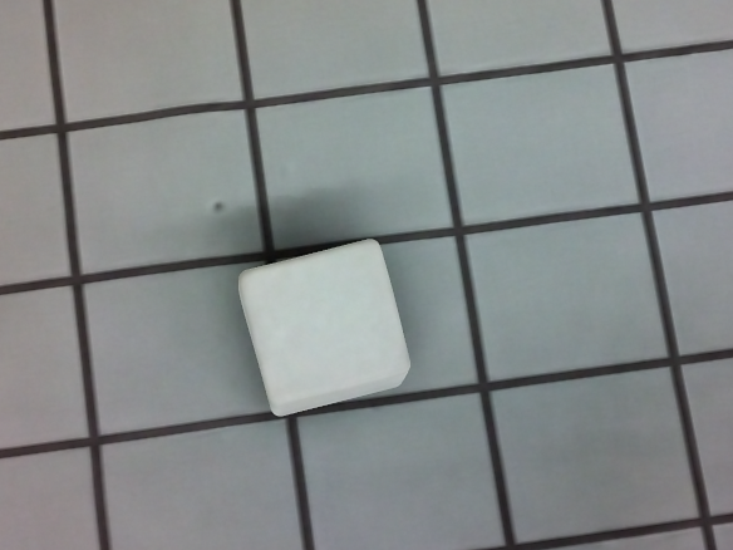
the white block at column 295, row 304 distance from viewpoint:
12.8 inches.
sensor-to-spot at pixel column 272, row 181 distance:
14.2 inches.
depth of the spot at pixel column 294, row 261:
12.9 inches.
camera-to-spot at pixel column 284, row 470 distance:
13.6 inches.
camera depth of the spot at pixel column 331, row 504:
13.6 inches.
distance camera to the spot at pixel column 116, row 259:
13.9 inches.
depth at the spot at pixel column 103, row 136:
14.2 inches.
